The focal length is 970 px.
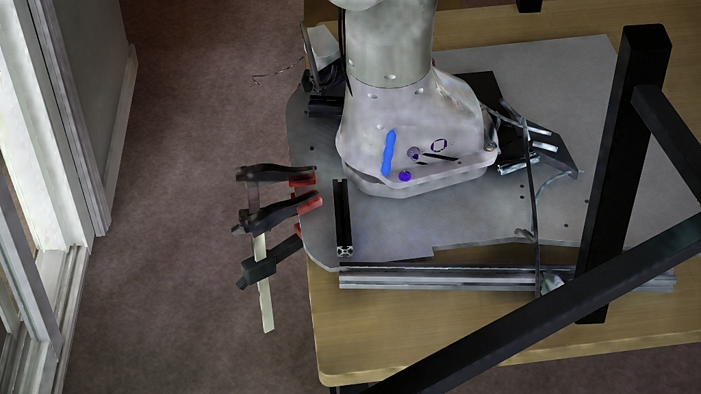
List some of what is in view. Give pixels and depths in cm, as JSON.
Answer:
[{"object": "black clamp", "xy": [269, 219], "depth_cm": 128.0}]

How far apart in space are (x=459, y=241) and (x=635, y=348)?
0.256m

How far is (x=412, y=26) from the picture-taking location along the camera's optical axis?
115.8 cm

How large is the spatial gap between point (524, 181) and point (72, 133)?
1096 millimetres

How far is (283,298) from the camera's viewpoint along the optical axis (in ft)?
7.051

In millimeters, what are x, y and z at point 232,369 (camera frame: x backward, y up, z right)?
(-2019, -359, -246)

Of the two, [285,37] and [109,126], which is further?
[285,37]

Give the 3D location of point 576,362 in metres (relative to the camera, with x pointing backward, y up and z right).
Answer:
(-2.030, -0.347, 0.473)

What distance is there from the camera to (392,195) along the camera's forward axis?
1.321m

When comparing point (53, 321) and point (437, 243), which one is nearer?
point (437, 243)

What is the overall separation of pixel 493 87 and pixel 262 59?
1.399m

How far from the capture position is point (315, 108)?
142.5 cm

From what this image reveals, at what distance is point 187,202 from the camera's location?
235.7 centimetres

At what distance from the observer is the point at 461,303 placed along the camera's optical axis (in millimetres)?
1209

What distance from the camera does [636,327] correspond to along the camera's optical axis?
118.0 centimetres

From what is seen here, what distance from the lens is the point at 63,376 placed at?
1.992m

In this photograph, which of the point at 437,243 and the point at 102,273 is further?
the point at 102,273

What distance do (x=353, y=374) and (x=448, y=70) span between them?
57.3 cm
